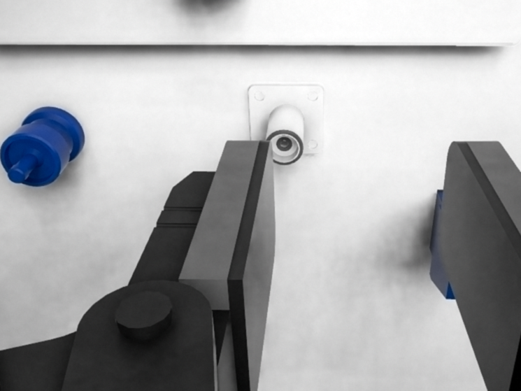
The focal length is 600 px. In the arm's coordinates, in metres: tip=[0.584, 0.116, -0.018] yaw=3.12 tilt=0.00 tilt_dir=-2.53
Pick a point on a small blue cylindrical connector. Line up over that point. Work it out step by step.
Small blue cylindrical connector: pixel (49, 127)
Going straight down, the gripper lands at: (345, 91)
Gap right in the image ≈ -0.067 m
Gap up in the image ≈ -0.005 m
Image right, in the arm's axes = (cos(yaw), sin(yaw)) = (cos(3.12), sin(3.12)) = (-1.000, 0.022)
Image up, in the arm's axes = (-sin(yaw), cos(yaw)) = (-0.022, -1.000)
Move = gap right × image right + gap up × image up = -0.067 × (-1.000, 0.022) + (-0.005) × (-0.022, -1.000) = (0.067, 0.004) m
Goal = tip + move = (0.584, 0.116) + (0.067, 0.004) = (0.651, 0.120) m
Length of the move = √(0.067² + 0.004²) = 0.067 m
Lined up already (within 0.02 m)? 0.067 ≥ 0.02, so no
